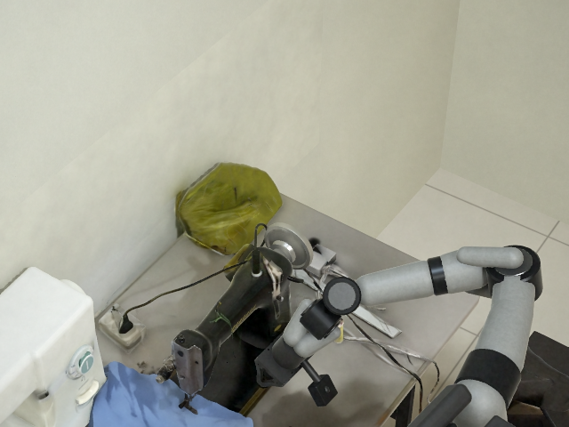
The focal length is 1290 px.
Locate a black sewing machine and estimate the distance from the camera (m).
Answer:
(219,338), 2.336 m

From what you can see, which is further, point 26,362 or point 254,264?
point 254,264

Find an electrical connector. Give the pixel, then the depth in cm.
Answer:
(123, 327), 251.6 cm

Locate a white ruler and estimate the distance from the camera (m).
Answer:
[394, 334], 2.560 m

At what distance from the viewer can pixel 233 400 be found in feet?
7.99

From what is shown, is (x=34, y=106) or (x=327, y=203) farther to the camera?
(x=327, y=203)

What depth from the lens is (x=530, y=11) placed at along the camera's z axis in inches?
135.34

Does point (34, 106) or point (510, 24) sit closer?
point (34, 106)

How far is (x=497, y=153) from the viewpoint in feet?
12.51

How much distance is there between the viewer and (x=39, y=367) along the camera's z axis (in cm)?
217.1

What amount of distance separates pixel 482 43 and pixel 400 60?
13.44 inches

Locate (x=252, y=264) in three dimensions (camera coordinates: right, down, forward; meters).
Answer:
(-0.058, 0.095, 2.394)

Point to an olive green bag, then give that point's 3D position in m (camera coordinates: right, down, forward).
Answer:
(230, 190), at (-0.114, -0.048, 2.729)

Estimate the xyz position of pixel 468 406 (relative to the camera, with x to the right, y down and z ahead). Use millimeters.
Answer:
(272, 283, 1902)

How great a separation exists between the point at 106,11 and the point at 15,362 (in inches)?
24.04

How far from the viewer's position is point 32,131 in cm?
216.5

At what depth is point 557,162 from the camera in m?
3.69

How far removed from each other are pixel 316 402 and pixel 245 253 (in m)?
0.43

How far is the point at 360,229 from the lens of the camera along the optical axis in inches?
143.19

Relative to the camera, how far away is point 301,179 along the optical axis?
3.16m

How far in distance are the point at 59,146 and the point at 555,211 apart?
77.54 inches
